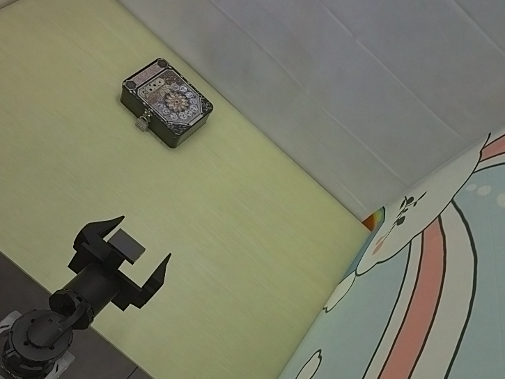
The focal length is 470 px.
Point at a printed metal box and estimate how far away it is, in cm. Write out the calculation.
Location: (165, 111)
Edges: (134, 73), (195, 130)
Apparent size = √((195 - 134)² + (130 - 73)²) = 83 px
Real size ≈ 18.2 cm
Distance = focal length · real size / apparent size = 470 · 18.2 / 83 = 103.1 cm
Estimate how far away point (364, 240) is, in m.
1.24
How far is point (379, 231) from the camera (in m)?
1.16
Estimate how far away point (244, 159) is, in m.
1.17
